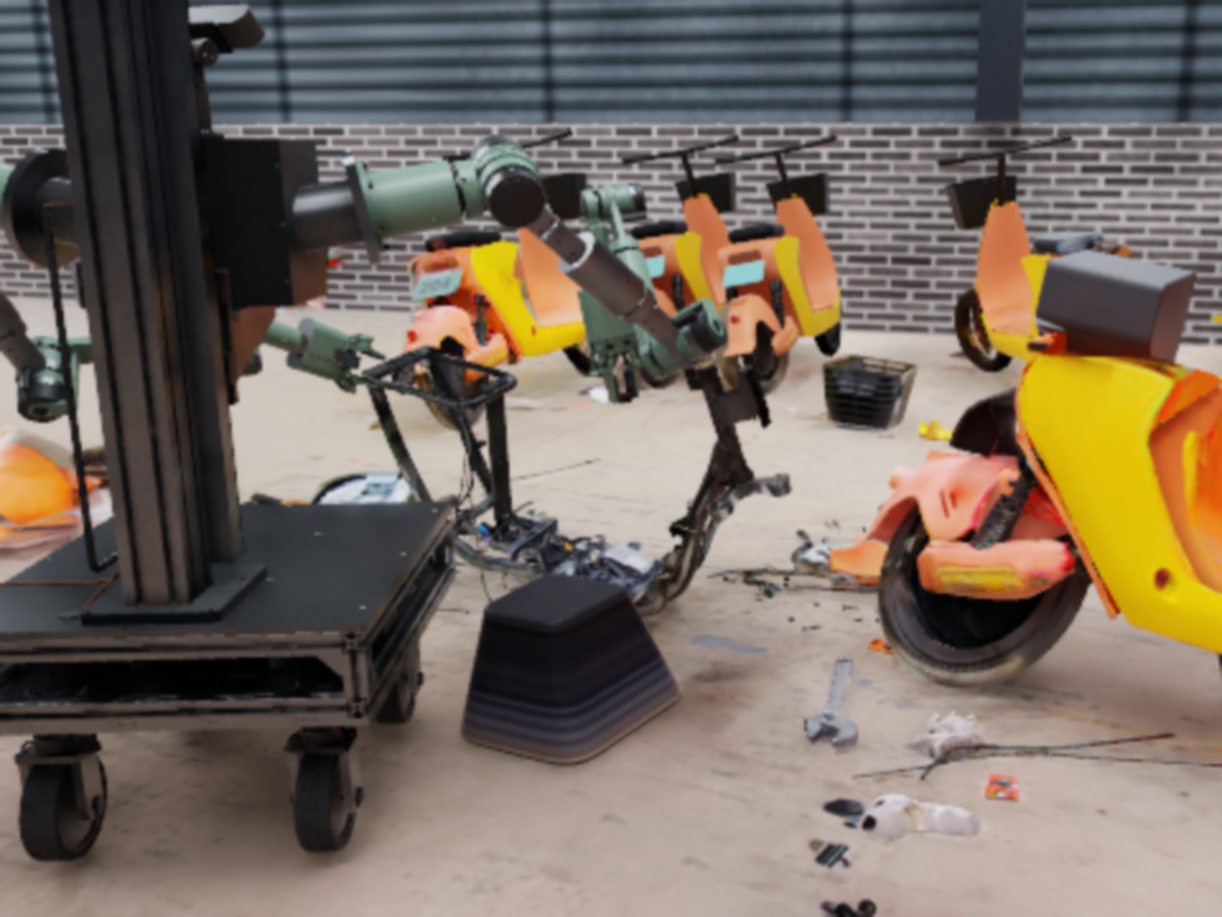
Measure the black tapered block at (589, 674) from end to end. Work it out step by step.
Physical size ≈ 37.5 cm
Edge pixels: (476, 652), (681, 693)
Size in pixels = √((681 − 476)² + (693 − 652)²) = 209 px
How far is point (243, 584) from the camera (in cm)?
162.8
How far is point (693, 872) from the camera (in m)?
1.653
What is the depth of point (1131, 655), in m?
2.394
